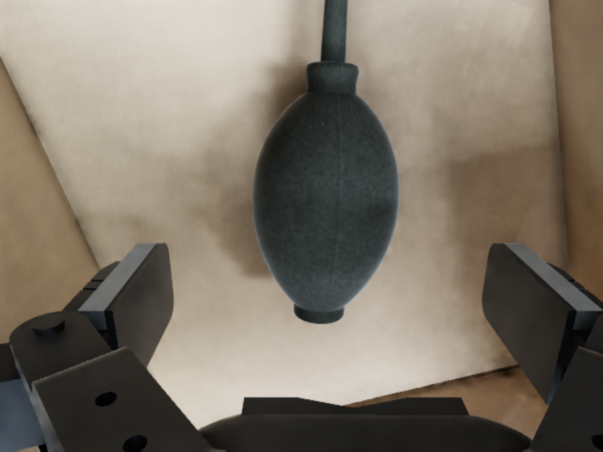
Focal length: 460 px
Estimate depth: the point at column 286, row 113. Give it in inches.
6.1 inches
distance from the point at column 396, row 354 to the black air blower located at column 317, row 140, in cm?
13.0 centimetres
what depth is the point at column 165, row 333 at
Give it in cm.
22.4 centimetres
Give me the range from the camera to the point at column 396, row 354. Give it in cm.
22.7 centimetres
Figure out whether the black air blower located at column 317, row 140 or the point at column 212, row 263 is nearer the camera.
the black air blower located at column 317, row 140
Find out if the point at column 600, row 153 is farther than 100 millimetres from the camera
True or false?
true
